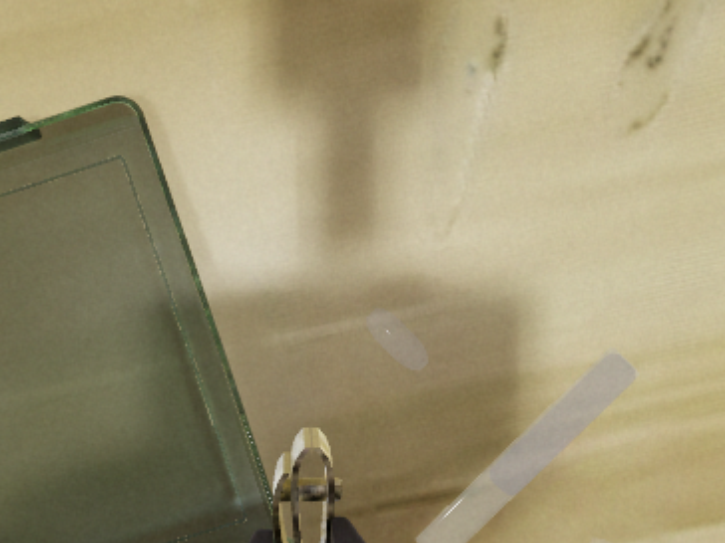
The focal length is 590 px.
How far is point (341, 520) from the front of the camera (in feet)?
0.32

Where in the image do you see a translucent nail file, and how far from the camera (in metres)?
[550, 438], 0.183 metres

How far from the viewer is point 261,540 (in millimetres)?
95

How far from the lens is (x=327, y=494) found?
9.9 cm

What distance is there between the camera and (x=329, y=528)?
0.326 ft
